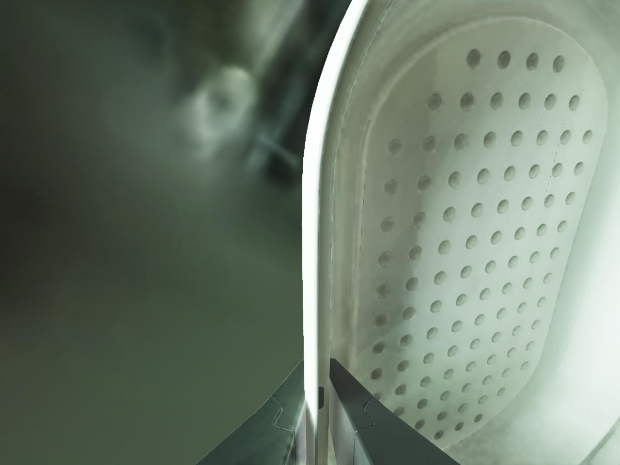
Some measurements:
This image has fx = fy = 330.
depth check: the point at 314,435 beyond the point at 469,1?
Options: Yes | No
No
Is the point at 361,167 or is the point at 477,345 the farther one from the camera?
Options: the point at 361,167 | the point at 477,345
the point at 477,345
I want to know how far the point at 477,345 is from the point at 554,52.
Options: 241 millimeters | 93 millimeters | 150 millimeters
150 millimeters
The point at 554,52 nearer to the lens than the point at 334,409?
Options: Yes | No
No
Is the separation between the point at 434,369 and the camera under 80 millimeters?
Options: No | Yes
No
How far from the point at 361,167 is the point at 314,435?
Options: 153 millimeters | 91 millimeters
91 millimeters
